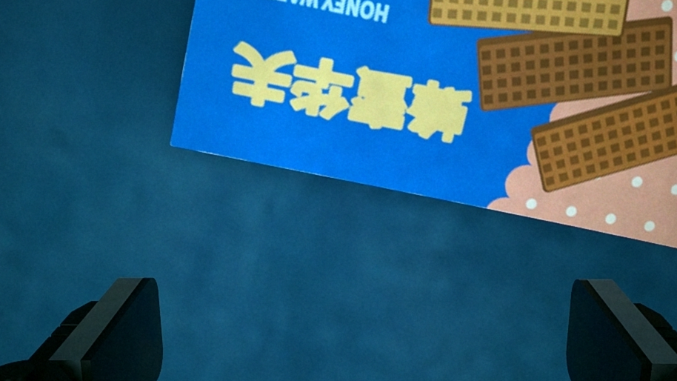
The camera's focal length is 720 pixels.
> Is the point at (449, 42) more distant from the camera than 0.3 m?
no
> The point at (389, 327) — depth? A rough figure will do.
0.29 m
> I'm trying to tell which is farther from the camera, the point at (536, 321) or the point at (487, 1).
the point at (536, 321)
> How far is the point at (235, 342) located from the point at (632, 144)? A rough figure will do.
0.17 m
